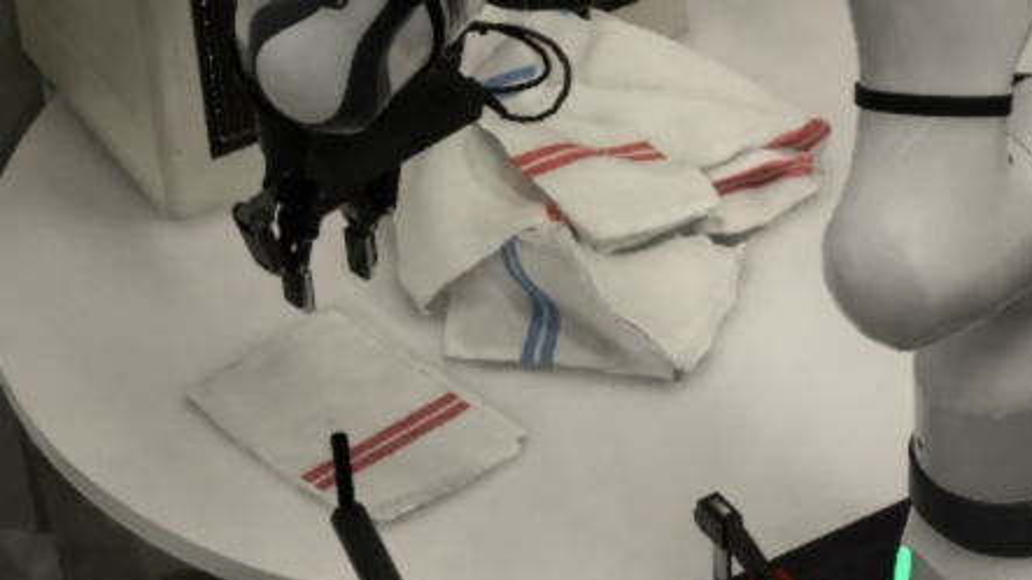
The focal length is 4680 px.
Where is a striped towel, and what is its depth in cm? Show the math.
Location: (760, 159)
Edges: (582, 80), (803, 199)
Apparent size = √((803 - 582)² + (199 - 80)²) = 251 px
Physical size ≈ 19.5 cm
Depth = focal length · physical size / apparent size = 4680 · 19.5 / 251 = 363.6 cm
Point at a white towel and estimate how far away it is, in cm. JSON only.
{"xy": [415, 413], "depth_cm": 343.1}
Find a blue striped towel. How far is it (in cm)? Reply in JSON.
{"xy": [665, 294], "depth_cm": 348.5}
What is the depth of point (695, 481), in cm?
336.4
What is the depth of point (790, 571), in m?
3.186
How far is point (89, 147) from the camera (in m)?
3.714
